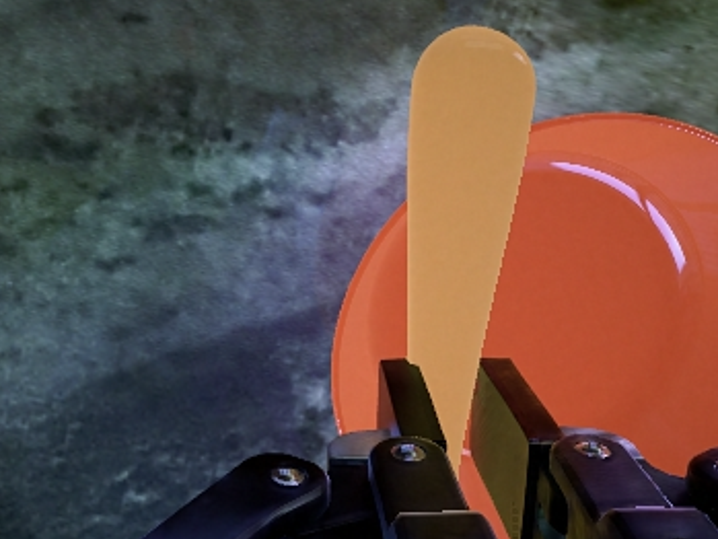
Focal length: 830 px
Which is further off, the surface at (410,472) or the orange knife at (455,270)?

The orange knife at (455,270) is farther.

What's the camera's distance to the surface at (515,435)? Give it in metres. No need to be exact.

Maybe 0.14 metres.

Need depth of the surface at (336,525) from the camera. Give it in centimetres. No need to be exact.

Maybe 11 centimetres.

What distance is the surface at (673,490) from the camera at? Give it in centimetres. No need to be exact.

Roughly 13 centimetres from the viewpoint.

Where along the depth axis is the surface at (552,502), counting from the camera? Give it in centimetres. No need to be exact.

13 centimetres or so.

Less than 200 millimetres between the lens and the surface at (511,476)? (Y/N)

Y

